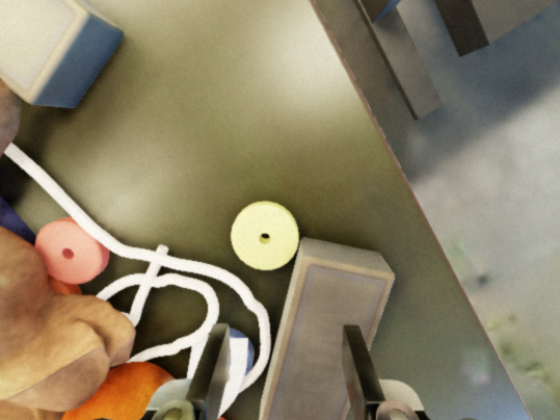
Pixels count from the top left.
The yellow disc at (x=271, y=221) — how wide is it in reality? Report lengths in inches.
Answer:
1.5 inches
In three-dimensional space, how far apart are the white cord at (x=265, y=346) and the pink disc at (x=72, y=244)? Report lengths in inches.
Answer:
5.0 inches
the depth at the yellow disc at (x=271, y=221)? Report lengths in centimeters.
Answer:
15.7 centimeters
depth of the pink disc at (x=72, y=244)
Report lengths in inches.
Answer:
6.4 inches
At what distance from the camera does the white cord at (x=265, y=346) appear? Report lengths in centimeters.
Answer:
17.7 centimeters
